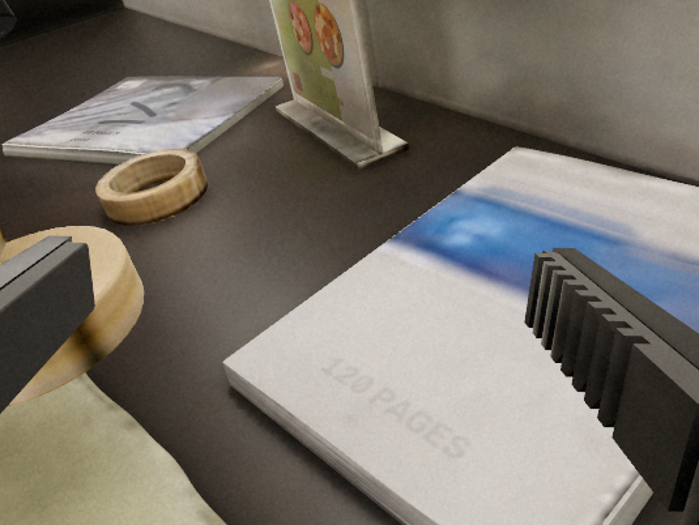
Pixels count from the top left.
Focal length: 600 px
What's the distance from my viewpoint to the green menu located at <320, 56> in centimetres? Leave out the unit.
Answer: 60.3
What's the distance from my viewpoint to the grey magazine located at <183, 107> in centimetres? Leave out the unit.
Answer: 77.9
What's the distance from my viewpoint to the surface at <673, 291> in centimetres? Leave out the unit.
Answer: 33.1
